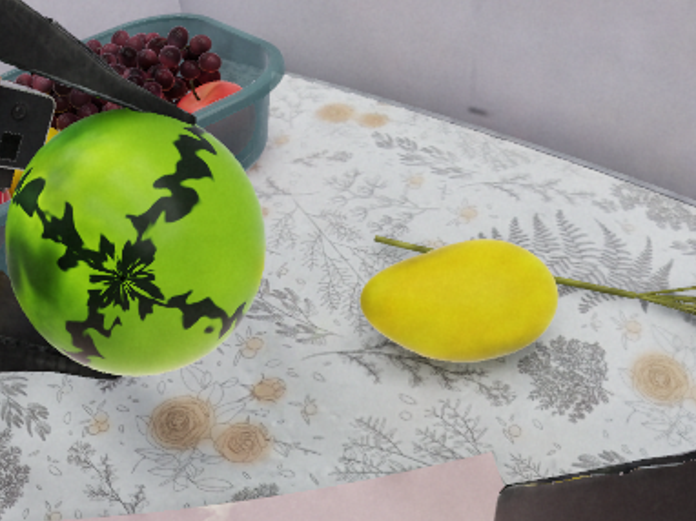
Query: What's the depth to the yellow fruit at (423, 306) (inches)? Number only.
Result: 13.7
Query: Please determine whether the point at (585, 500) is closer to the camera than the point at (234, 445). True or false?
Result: true
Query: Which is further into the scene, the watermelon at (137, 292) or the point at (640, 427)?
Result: point at (640, 427)
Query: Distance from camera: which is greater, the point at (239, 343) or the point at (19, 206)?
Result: point at (239, 343)
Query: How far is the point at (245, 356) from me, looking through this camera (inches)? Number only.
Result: 16.1
